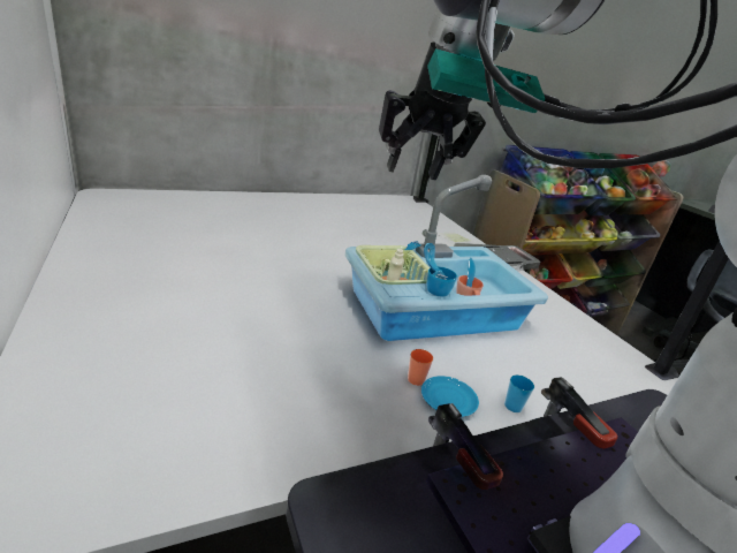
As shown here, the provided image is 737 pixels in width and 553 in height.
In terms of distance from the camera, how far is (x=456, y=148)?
0.62m

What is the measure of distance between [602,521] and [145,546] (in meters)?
0.47

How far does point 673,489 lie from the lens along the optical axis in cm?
30.8

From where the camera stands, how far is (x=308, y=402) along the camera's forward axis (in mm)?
711

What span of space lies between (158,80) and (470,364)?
121.9 centimetres

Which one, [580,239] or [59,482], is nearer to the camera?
[59,482]

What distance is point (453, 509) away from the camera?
433mm

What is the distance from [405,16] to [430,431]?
1.39 meters

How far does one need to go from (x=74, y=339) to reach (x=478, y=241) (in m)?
1.15

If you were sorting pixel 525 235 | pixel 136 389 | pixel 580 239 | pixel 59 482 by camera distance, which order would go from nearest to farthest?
pixel 59 482
pixel 136 389
pixel 525 235
pixel 580 239

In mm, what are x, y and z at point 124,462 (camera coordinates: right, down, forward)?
(-313, 239, 571)

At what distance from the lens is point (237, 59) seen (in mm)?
1381

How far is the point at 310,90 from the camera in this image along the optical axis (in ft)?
4.93

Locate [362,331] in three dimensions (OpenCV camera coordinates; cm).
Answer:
(-1.3, 11.2, 91.1)

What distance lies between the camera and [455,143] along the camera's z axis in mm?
634

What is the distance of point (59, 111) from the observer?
1.19m

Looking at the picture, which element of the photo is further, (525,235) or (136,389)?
(525,235)
